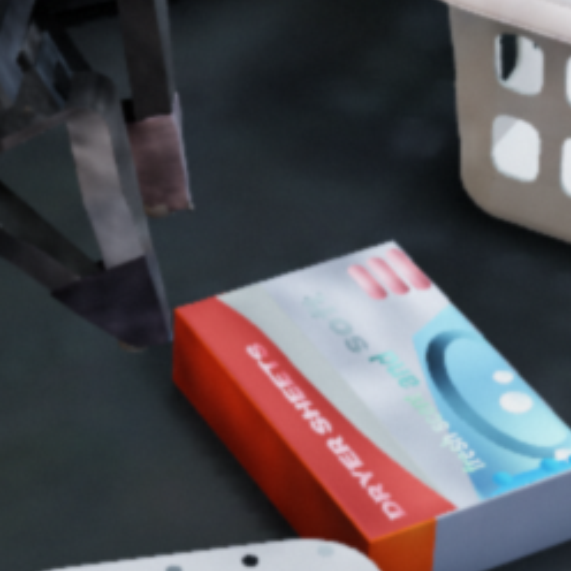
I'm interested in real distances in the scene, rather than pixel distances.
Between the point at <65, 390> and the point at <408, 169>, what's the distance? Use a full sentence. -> The vector from the point at <65, 390> to the point at <408, 169> has a length of 16.6 cm.
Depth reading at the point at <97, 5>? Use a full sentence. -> The camera depth at the point at <97, 5> is 122.2 cm.
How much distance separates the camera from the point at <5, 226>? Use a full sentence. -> Measured from the camera, the point at <5, 226> is 79.1 cm away.
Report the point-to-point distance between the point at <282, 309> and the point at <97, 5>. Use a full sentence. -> distance from the point at <282, 309> to the point at <97, 5> is roughly 22.5 cm
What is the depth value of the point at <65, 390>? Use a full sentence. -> The point at <65, 390> appears at a camera distance of 104.8 cm.
